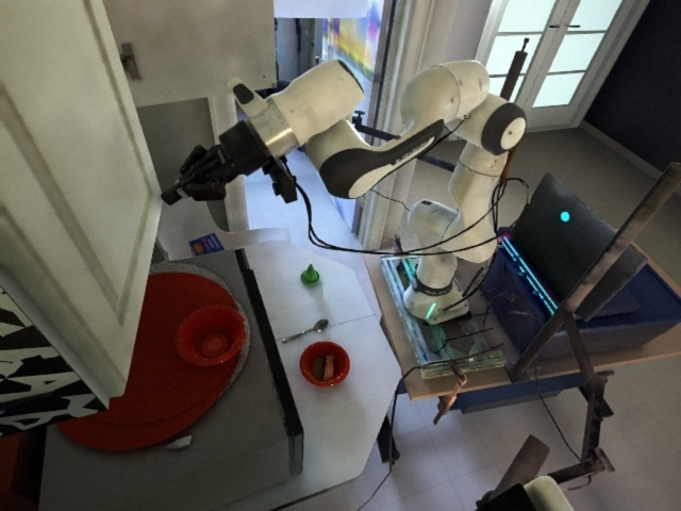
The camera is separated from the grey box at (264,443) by 75.1 centimeters.
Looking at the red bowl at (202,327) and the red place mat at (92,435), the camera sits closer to the red place mat.
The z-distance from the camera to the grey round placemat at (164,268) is 101.4 centimeters.
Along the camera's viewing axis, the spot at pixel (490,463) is 172.6 centimeters out.
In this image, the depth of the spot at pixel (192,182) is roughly 59.9 centimeters.
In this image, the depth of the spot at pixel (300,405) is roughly 111.2 centimeters.
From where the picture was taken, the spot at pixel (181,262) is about 104.8 centimeters away.
